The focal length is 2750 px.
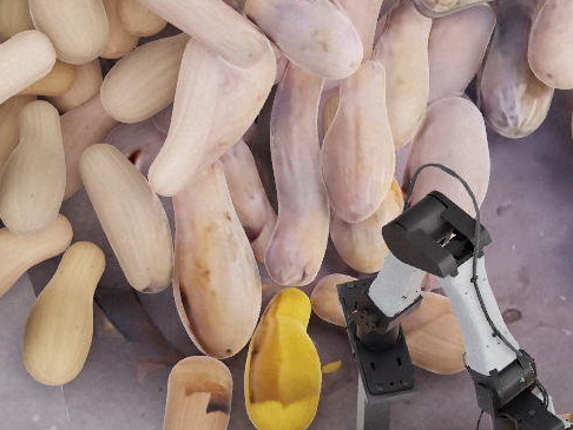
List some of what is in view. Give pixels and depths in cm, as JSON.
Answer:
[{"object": "unpeeled squash", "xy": [230, 310], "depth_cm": 439.4}]

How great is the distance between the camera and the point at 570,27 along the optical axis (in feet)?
15.021

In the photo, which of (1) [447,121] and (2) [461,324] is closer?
(2) [461,324]

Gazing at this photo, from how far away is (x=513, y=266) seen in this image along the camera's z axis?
15.049ft

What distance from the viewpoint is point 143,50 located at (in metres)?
4.498

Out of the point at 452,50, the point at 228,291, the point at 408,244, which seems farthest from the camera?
the point at 452,50

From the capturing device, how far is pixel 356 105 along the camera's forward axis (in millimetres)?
4462

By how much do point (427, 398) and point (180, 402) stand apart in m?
0.413

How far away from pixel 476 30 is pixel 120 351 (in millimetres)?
835

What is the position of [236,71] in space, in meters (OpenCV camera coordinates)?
(-0.080, -0.230, 4.401)

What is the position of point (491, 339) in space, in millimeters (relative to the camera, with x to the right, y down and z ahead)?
(281, 172, 3777)

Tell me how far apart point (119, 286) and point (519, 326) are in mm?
663

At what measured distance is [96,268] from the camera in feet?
14.775

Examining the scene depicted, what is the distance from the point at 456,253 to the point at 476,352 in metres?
0.152

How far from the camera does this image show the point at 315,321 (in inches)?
178.20

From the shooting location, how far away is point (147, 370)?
4471 mm

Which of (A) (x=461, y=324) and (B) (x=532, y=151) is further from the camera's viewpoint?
(B) (x=532, y=151)

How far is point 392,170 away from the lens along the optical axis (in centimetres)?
445.2
